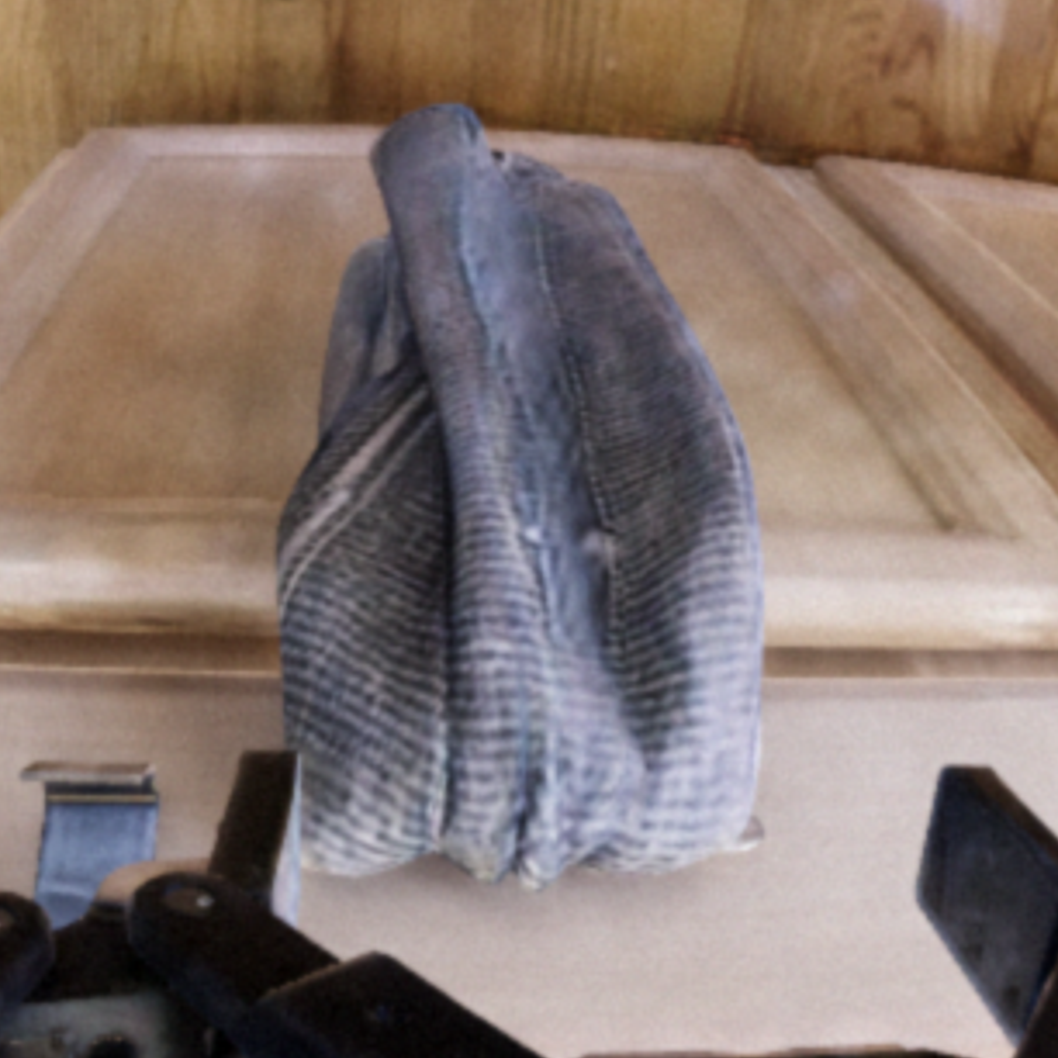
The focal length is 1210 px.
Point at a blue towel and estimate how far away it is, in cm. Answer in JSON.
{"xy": [565, 637], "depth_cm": 25.9}
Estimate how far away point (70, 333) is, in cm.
52.2
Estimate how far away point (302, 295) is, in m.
0.559
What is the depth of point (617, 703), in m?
0.259
